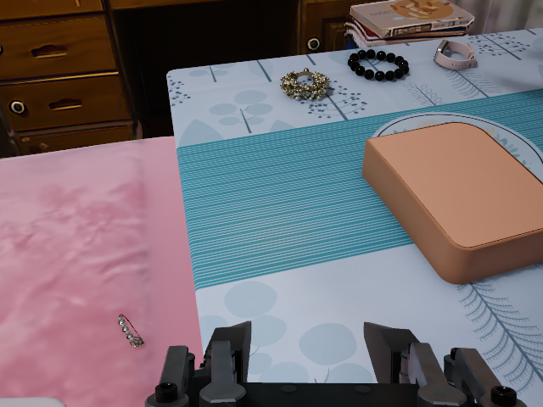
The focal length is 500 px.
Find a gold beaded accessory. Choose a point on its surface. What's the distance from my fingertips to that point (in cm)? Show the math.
Where the fingertips would meet: at (307, 324), depth ≈ 23.2 cm
Gold beaded accessory: at (320, 90), depth ≈ 71.0 cm
Ahead = object depth − fingertip depth = 71.0 − 23.2 = 47.8 cm
Right of the fingertips ≈ 5.2 cm
Down from the fingertips ≈ -21.5 cm
Distance = √(ahead² + right² + down²) = √(47.8² + 5.2² + (-21.5)²) = 52.7 cm
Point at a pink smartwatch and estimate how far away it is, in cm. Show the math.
Pixel: (459, 48)
Opposite edges: (436, 52), (475, 58)
Size in pixels = √((475 − 436)² + (58 − 52)²) = 39 px
Real size ≈ 6.0 cm
Depth = focal length × real size ÷ size in pixels = 500 × 6.0 ÷ 39 = 76.9 cm
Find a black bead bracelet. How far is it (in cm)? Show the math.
Pixel: (354, 59)
Opposite edges: (347, 61), (408, 70)
Size in pixels = √((408 − 347)² + (70 − 61)²) = 62 px
Real size ≈ 9.4 cm
Depth = focal length × real size ÷ size in pixels = 500 × 9.4 ÷ 62 = 75.8 cm
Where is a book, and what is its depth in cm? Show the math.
Pixel: (378, 13)
Opposite edges: (360, 23), (463, 8)
Size in pixels = √((463 − 360)² + (23 − 8)²) = 104 px
Real size ≈ 25.8 cm
Depth = focal length × real size ÷ size in pixels = 500 × 25.8 ÷ 104 = 124.0 cm
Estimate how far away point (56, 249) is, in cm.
67.9
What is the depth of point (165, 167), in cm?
80.6
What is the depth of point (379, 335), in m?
0.19
